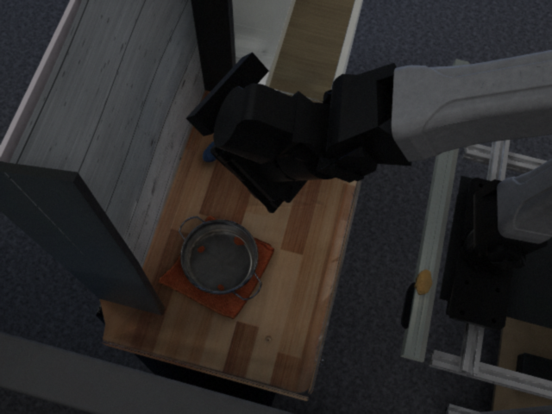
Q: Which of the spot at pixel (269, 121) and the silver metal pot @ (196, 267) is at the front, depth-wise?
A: the spot at pixel (269, 121)
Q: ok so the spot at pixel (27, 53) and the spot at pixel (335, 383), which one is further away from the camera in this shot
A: the spot at pixel (27, 53)
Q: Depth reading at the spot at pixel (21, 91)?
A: 1559 millimeters
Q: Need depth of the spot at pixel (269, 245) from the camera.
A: 800 millimeters
